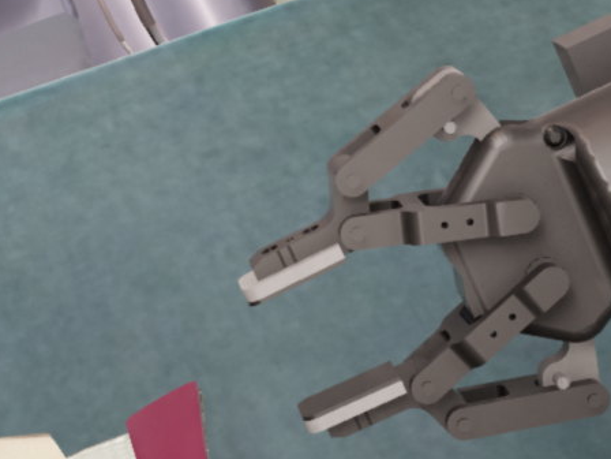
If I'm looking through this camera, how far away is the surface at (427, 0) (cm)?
118.8 cm
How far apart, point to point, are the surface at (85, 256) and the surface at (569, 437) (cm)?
24.5 cm
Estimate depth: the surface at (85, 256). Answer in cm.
111.1 cm
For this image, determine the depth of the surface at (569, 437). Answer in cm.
106.5 cm
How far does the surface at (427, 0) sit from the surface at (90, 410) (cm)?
28.4 cm
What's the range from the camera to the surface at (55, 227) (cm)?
111.8 cm
